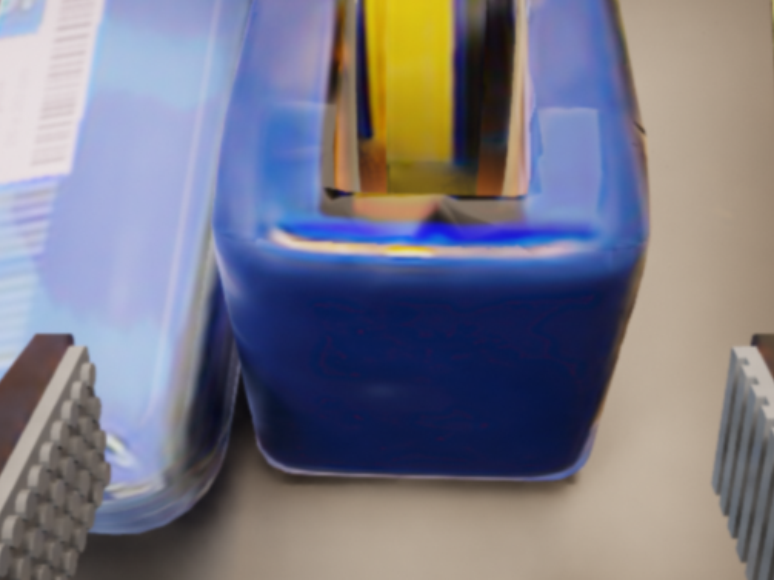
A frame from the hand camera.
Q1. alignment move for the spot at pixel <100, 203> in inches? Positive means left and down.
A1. [2.2, -0.2]

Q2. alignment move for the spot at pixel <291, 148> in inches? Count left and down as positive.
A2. [0.7, -1.0]

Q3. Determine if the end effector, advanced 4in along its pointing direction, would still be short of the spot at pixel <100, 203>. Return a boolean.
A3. false

